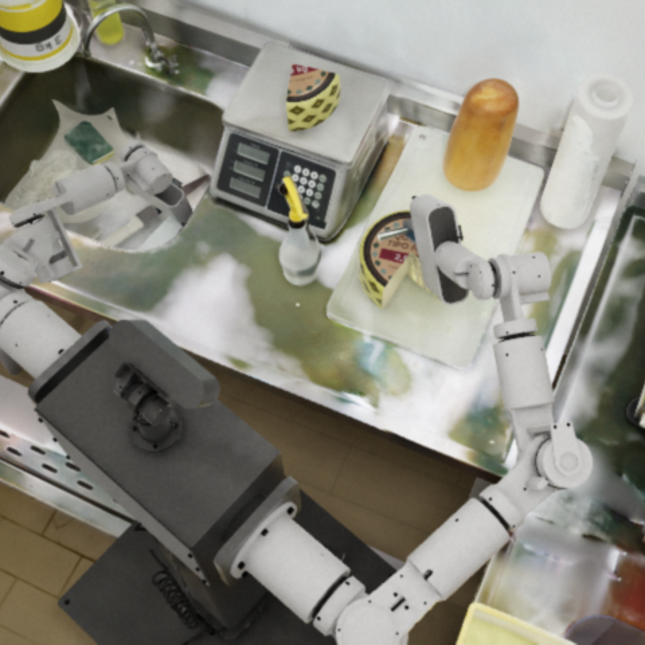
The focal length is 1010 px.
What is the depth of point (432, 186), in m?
2.158
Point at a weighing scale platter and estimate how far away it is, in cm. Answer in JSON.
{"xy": [261, 120], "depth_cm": 204.7}
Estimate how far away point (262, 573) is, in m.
1.368
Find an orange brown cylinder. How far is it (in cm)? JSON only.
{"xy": [477, 147], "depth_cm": 200.7}
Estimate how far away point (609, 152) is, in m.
1.904
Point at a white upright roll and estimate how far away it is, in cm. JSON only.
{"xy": [567, 199], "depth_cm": 203.6}
